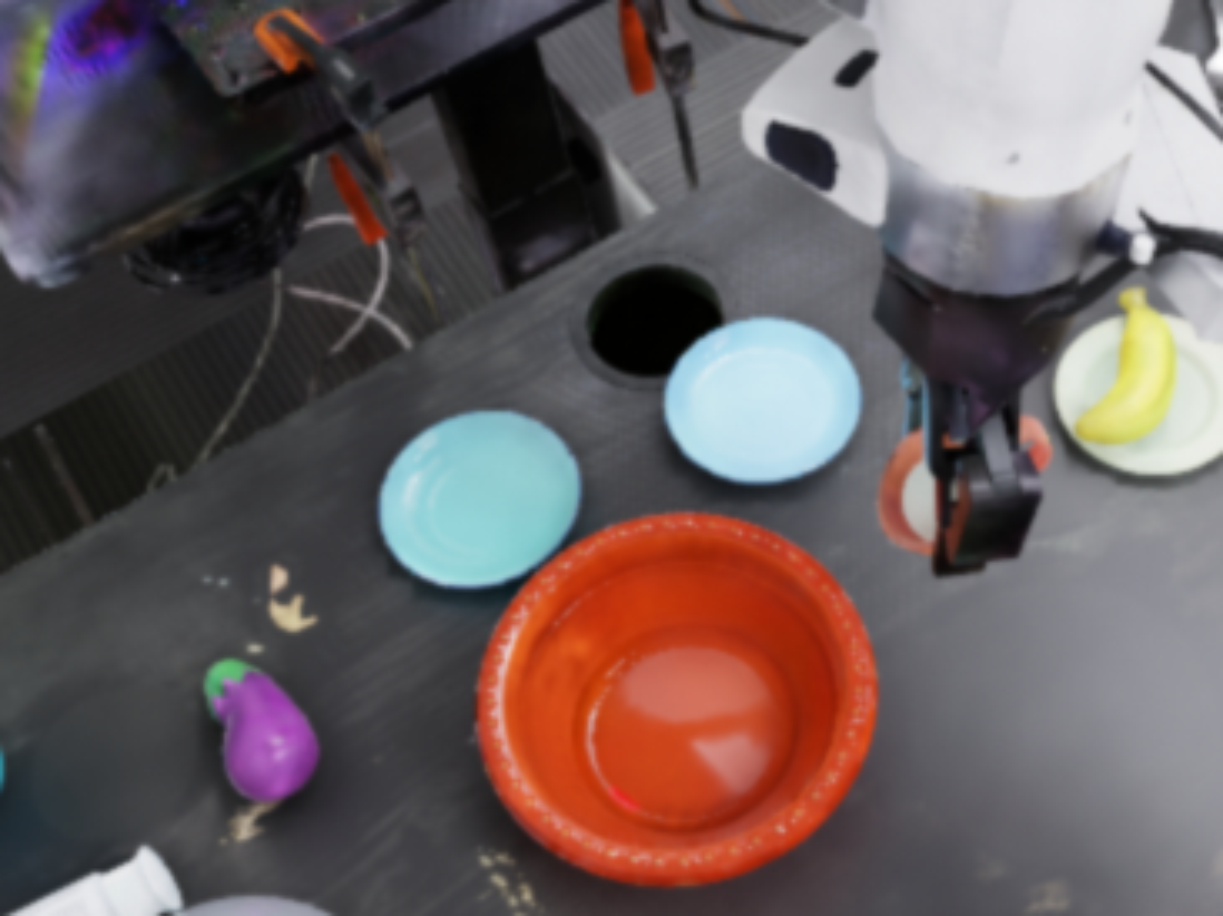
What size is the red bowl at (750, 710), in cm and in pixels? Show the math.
Real size: about 17.7 cm
Edge pixels: (475, 700), (877, 700)
Apparent size = 877 - 475 = 402 px
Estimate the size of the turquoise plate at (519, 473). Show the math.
Real size: about 10.0 cm
Edge pixels: (387, 545), (570, 454)
Apparent size = sqrt((570 - 387)^2 + (545 - 454)^2) = 204 px
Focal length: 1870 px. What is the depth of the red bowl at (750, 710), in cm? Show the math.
Distance from the camera = focal length * real size / apparent size = 1870 * 17.7 / 402 = 82.3 cm
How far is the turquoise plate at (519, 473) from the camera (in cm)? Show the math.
Distance from the camera = focal length * real size / apparent size = 1870 * 10.0 / 204 = 91.7 cm
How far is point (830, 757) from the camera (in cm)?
81.0
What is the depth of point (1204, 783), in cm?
85.2
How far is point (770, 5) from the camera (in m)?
2.126
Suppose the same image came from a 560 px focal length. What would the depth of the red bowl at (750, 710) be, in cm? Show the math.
Distance from the camera = focal length * real size / apparent size = 560 * 17.7 / 402 = 24.7 cm
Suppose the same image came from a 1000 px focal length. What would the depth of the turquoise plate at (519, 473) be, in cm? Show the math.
Distance from the camera = focal length * real size / apparent size = 1000 * 10.0 / 204 = 49.0 cm
